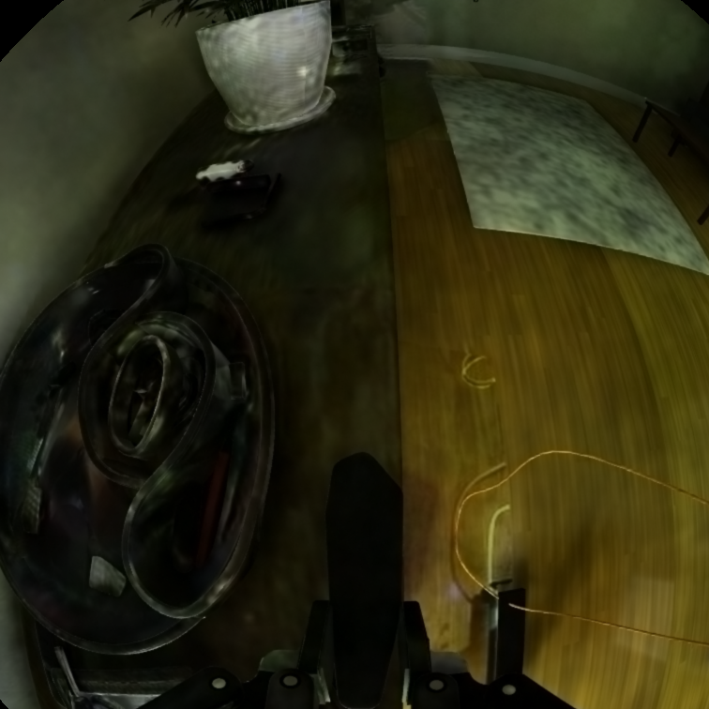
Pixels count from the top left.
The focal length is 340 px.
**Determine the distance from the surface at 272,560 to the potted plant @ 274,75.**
45.9 centimeters

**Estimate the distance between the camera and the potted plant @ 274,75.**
29.2 centimeters

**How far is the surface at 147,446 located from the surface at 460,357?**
97.2 centimeters

